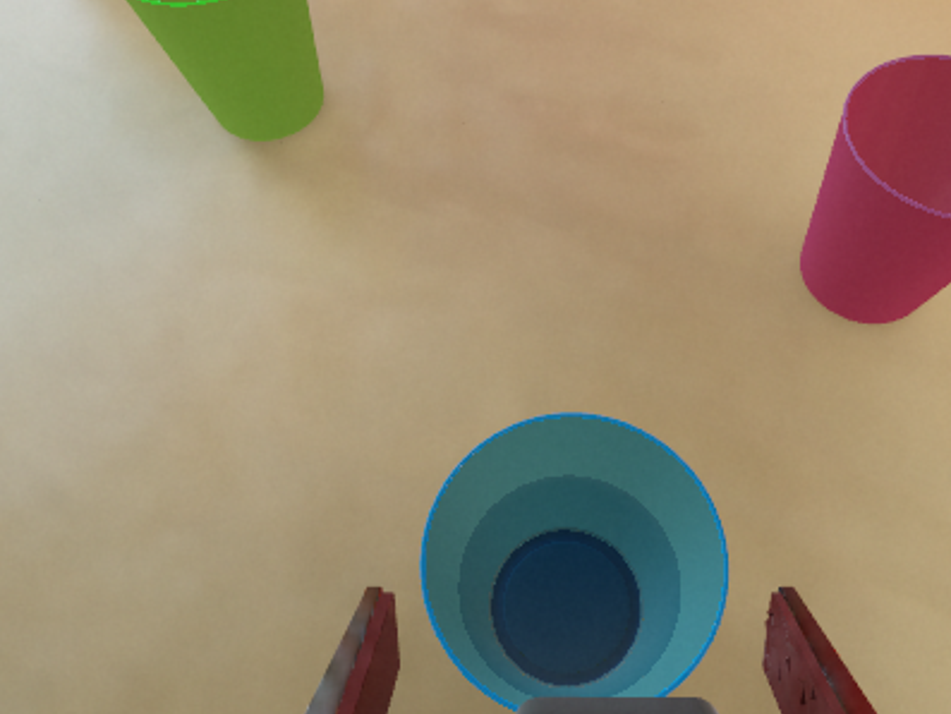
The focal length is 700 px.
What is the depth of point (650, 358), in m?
0.290
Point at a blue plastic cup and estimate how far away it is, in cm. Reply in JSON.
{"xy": [554, 523], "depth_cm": 21.4}
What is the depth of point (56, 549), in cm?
25.5
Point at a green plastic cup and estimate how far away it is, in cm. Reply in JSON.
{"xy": [235, 29], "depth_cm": 28.1}
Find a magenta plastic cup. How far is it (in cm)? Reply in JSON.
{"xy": [911, 161], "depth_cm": 28.8}
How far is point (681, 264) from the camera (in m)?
0.311
